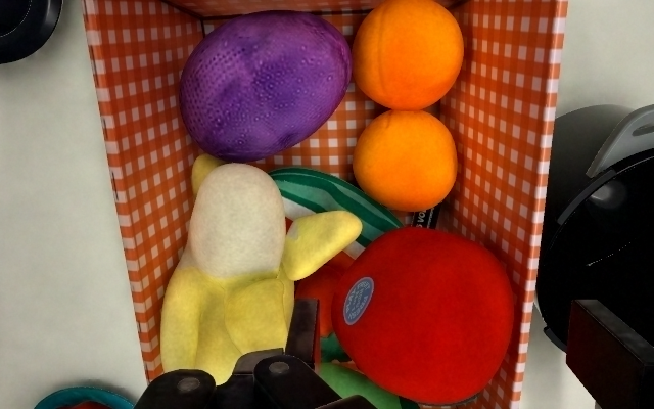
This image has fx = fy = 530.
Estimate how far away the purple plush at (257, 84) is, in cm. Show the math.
Actual size ≈ 8.5 cm
Edge pixels: (183, 122), (346, 40)
Size in pixels = √((346 - 183)² + (122 - 40)²) = 182 px
Depth = focal length × actual size / size in pixels = 530 × 8.5 / 182 = 24.8 cm
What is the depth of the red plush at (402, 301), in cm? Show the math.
Actual size ≈ 7.8 cm
Edge pixels: (345, 273), (505, 353)
Size in pixels = √((505 - 345)² + (353 - 273)²) = 179 px
Depth = focal length × actual size / size in pixels = 530 × 7.8 / 179 = 23.1 cm
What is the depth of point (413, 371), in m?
0.21
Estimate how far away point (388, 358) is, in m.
0.21
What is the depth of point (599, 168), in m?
0.22
